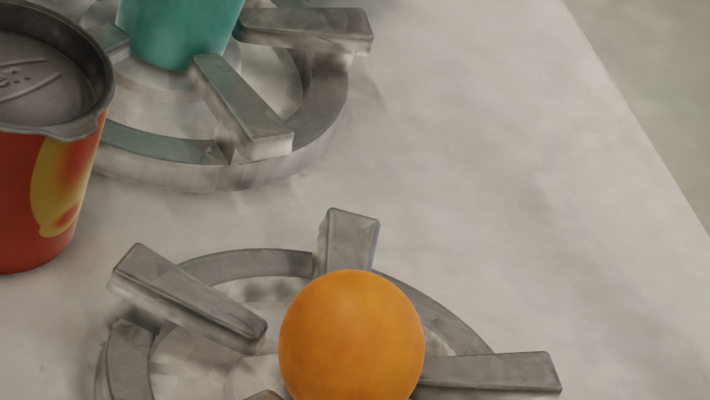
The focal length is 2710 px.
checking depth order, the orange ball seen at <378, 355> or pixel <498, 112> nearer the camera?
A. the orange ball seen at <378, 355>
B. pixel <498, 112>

A.

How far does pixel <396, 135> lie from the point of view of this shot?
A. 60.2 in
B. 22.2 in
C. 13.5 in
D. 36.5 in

D.

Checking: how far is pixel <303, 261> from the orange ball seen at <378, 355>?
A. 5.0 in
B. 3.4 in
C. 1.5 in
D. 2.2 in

B.

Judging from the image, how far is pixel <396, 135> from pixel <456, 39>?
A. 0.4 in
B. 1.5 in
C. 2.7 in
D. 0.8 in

C.

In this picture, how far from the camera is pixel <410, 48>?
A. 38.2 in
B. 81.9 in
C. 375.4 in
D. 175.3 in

A.

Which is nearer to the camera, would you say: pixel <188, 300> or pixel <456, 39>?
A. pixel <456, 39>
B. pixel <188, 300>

B.

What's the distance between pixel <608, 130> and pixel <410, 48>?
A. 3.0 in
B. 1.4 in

A.

